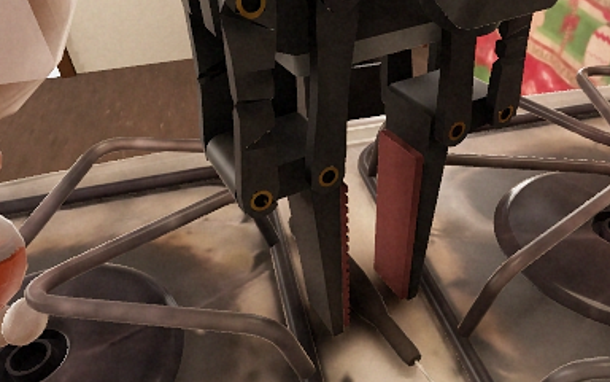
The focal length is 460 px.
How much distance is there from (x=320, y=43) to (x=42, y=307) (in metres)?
0.122

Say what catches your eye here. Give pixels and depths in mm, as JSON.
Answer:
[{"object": "dark handled awl", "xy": [362, 295], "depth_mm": 180}]

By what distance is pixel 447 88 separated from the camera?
0.129 meters

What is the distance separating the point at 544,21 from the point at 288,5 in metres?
1.229

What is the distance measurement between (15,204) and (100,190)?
4.4cm

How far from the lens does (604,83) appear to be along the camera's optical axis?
3.068 ft

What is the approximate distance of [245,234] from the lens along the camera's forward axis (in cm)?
23.4

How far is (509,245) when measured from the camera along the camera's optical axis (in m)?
0.210

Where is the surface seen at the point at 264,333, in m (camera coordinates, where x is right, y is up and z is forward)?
(-0.012, -0.044, 0.139)

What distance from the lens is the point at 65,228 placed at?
0.248 metres

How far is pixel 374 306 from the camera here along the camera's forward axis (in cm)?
17.6

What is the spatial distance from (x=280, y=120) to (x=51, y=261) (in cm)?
15.5

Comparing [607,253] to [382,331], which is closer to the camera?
[382,331]

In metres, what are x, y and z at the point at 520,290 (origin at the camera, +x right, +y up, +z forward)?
(0.093, -0.043, 0.191)

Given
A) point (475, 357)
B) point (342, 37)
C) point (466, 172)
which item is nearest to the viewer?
point (342, 37)

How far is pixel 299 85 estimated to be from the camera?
810 mm

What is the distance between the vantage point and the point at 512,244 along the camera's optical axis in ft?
0.688

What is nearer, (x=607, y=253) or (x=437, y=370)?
(x=437, y=370)
